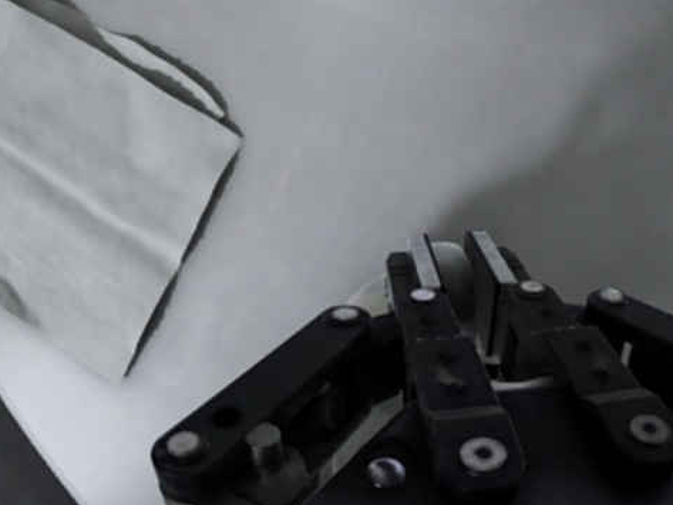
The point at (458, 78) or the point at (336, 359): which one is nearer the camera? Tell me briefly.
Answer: That's the point at (336, 359).
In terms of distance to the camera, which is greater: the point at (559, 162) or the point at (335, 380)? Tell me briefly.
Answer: The point at (559, 162), by depth.
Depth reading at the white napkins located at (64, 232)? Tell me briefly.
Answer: I'd say 0.269 m.
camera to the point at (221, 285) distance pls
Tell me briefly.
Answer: The point at (221, 285) sits about 0.276 m away.
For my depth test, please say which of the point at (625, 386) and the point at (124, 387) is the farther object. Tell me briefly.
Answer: The point at (124, 387), I'd say.
